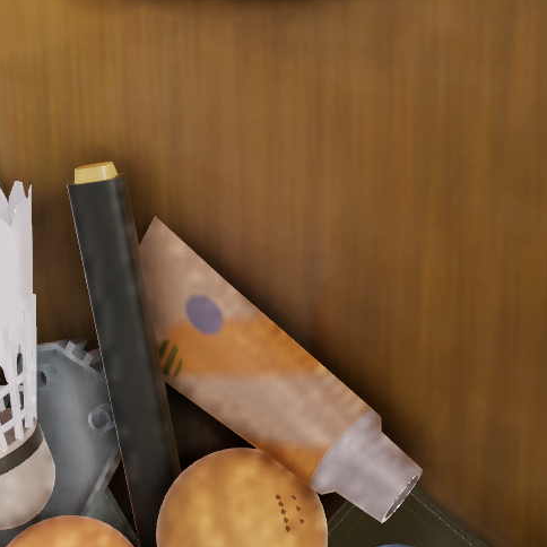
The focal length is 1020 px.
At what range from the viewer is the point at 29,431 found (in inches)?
9.23

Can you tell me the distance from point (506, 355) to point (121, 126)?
10.2 centimetres

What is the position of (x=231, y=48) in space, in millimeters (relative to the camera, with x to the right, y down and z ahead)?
(-10, -50, 228)

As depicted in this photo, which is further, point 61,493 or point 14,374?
point 61,493

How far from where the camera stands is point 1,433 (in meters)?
0.23

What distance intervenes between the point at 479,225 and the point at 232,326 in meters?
0.06

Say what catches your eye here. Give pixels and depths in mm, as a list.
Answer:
- orange squeeze tube (286, 396): 219 mm
- orange ball (251, 504): 213 mm

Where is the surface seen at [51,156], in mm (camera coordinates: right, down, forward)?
(-54, -29, 246)

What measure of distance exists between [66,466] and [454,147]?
0.12m

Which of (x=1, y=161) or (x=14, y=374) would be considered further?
(x=1, y=161)

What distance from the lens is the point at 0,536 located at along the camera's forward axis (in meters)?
0.27

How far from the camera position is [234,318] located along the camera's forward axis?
0.23m

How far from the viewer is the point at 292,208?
23.1 cm

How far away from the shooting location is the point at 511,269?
0.22m

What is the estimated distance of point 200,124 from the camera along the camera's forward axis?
0.23 meters

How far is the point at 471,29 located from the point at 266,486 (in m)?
0.10

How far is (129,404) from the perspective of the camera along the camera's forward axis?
232 mm
